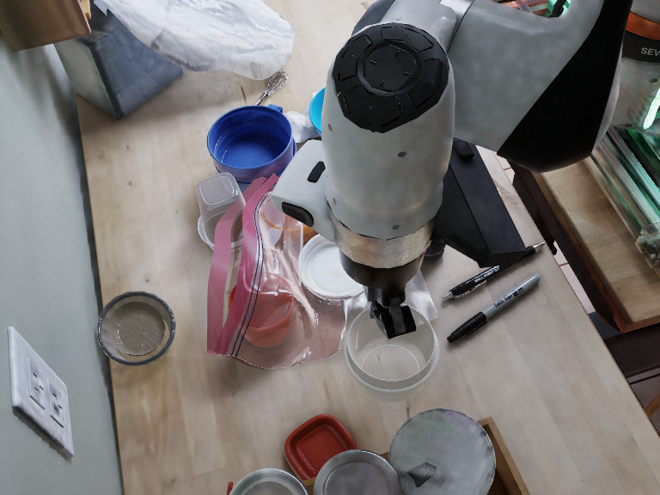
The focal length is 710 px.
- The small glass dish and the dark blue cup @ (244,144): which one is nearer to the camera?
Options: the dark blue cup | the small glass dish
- the small glass dish
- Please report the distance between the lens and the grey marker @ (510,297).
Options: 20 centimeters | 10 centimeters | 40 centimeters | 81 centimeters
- 81 centimeters
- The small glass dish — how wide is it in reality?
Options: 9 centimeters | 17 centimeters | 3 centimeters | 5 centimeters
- 9 centimeters
